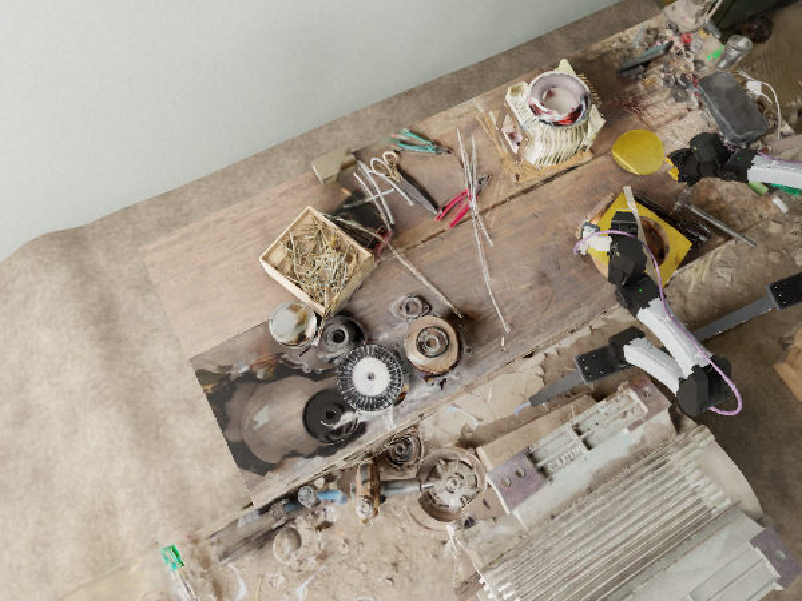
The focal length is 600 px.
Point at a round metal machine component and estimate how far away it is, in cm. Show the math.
Pixel: (441, 350)
Edge pixels: (422, 316), (442, 379)
Apparent span = √((442 - 422)² + (379 - 316)²) = 66 px
True span ≈ 17.2 cm
Depth = focal length × true span / apparent span = 600 × 17.2 / 66 = 156.4 cm
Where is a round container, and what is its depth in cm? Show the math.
Pixel: (288, 319)
Edge pixels: (269, 325), (316, 325)
Apparent span = 316 - 269 = 47 px
True span ≈ 12.0 cm
Depth = focal length × true span / apparent span = 600 × 12.0 / 47 = 153.2 cm
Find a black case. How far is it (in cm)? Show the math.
Pixel: (735, 104)
Edge pixels: (705, 76), (754, 137)
Apparent span = √((754 - 705)² + (137 - 76)²) = 78 px
True span ≈ 25.2 cm
Depth = focal length × true span / apparent span = 600 × 25.2 / 78 = 193.8 cm
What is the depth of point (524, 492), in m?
1.708
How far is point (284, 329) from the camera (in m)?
1.536
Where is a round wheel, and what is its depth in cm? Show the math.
Pixel: (377, 387)
Edge pixels: (349, 403), (396, 356)
Apparent span = √((396 - 349)² + (403 - 356)²) = 66 px
True span ≈ 16.0 cm
Depth = focal length × true span / apparent span = 600 × 16.0 / 66 = 145.5 cm
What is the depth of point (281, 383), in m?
1.578
